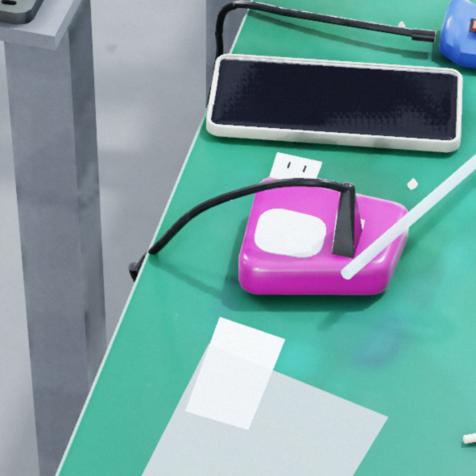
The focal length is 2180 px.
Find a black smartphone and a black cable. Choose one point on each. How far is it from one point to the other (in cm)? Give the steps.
Black smartphone: at (397, 92), depth: about 141.7 cm
Black cable: at (427, 36), depth: about 145.1 cm
Offset across the image: about 4.5 cm
Depth offset = 145.1 - 141.7 = 3.4 cm
Total distance = sqrt(offset across the image^2 + depth offset^2) = sqrt(4.5^2 + 3.4^2) = 5.6 cm
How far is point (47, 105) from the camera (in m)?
1.623
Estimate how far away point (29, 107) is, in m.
1.630
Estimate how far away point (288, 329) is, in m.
1.277
